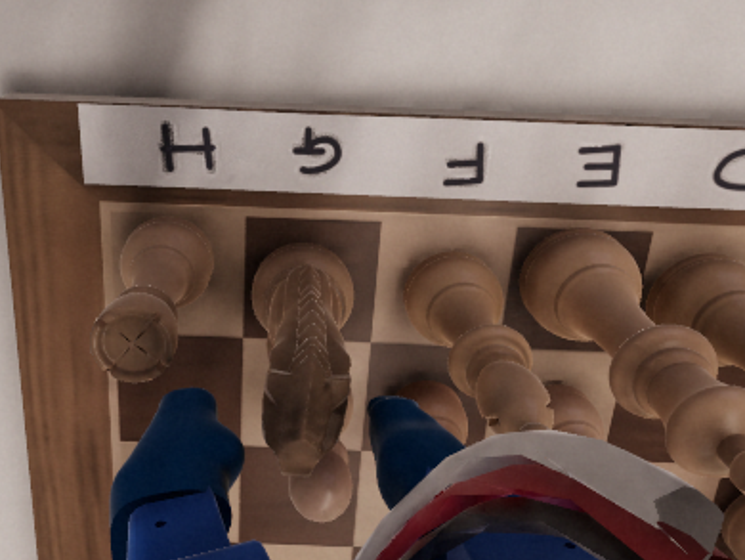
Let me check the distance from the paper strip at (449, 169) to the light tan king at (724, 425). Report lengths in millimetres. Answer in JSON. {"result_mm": 90}
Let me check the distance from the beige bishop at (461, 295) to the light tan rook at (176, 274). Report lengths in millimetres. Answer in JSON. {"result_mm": 77}
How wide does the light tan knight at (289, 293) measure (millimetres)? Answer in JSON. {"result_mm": 18}
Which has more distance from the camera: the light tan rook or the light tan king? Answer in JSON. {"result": "light tan rook"}
